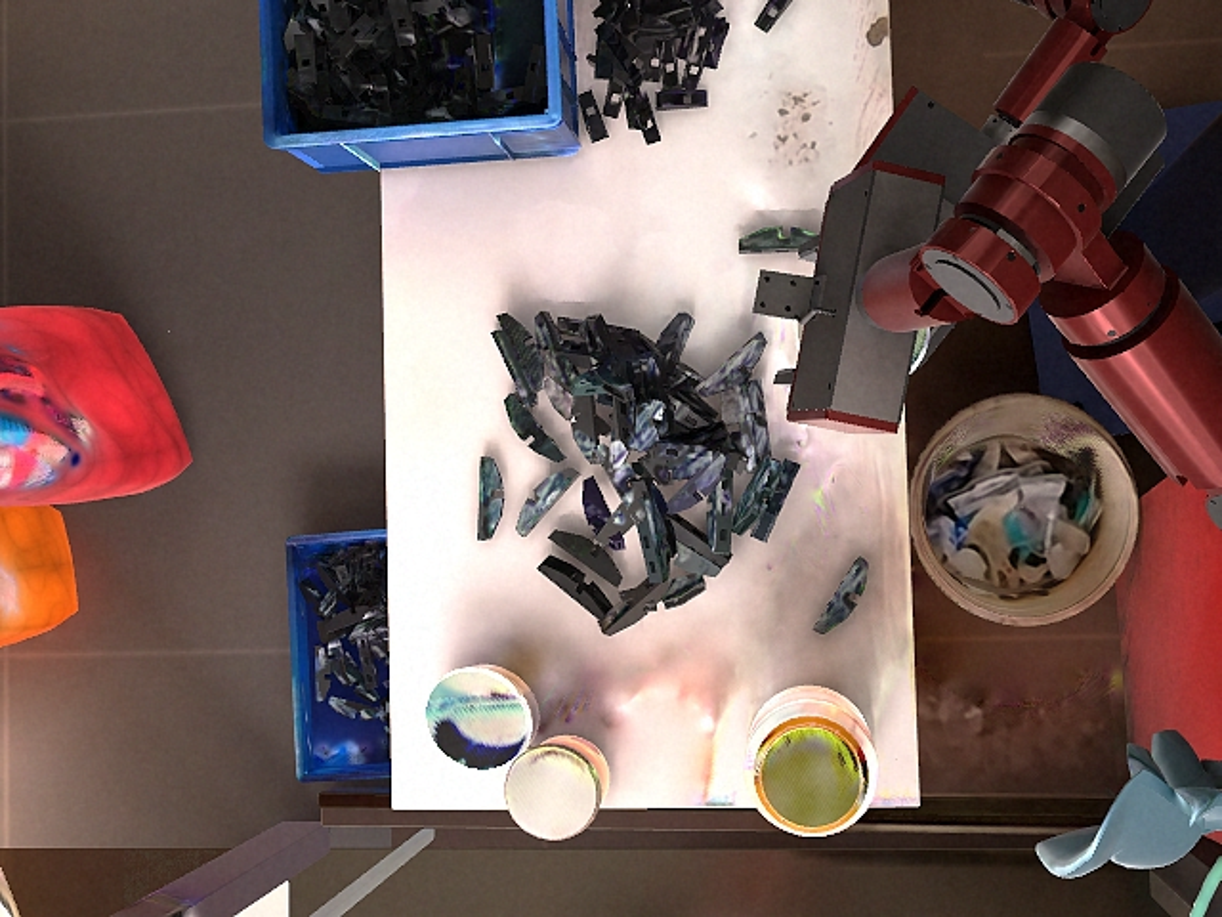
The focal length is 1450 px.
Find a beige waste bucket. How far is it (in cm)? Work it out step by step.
Location: (1024, 493)
Opposite edges: (1023, 393), (1023, 626)
Size in pixels = 626 - 393 = 233 px
Physical size ≈ 27.9 cm
Distance = focal length × physical size / size in pixels = 1450 × 27.9 / 233 = 173.6 cm
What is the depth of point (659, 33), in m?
1.267
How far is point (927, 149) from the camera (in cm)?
102.8
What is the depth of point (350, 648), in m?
1.977
